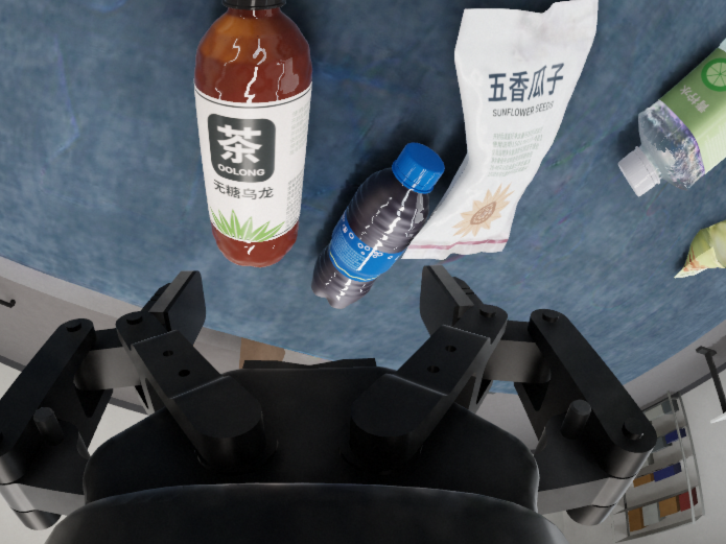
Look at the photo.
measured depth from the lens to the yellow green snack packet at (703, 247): 0.349 metres
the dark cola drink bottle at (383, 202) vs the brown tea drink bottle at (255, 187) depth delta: 0.042 metres
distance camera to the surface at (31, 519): 0.050 metres
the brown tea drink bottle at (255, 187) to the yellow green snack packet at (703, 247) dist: 0.492 metres
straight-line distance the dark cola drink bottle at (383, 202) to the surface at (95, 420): 0.213 metres
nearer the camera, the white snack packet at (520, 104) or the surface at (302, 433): the surface at (302, 433)
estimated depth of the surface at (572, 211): 0.332 metres
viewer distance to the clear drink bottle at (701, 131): 0.195 metres
